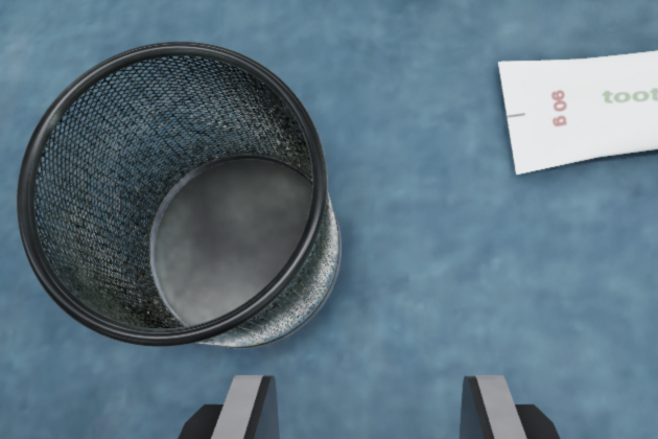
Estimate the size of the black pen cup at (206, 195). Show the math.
Real size ~ 8.8 cm
Opposite edges: (16, 195), (329, 195)
Apparent size = 329 - 16 = 313 px
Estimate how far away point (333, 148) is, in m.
0.28
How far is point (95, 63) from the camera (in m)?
0.29
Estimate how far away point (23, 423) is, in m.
0.26
